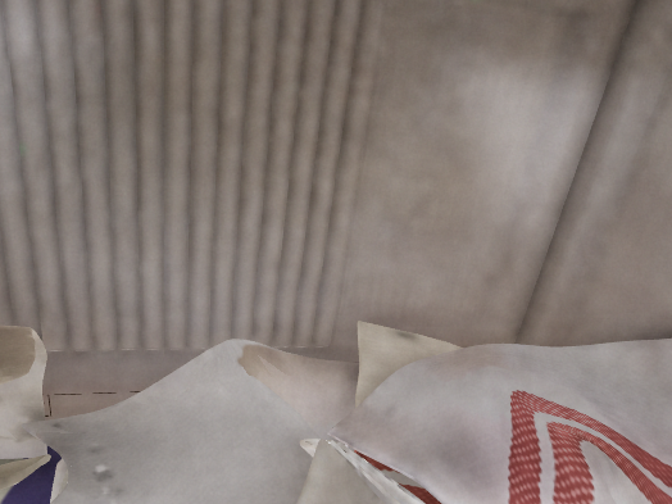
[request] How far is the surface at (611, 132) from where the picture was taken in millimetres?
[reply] 259 millimetres
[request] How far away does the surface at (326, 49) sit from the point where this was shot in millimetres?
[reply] 224 millimetres
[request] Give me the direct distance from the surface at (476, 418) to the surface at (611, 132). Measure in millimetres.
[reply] 183 millimetres
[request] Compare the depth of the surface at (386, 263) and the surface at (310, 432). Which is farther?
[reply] the surface at (386, 263)
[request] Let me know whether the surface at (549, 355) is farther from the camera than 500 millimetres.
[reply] no
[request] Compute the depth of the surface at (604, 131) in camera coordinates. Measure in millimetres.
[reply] 263 millimetres
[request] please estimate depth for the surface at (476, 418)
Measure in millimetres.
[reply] 142 millimetres
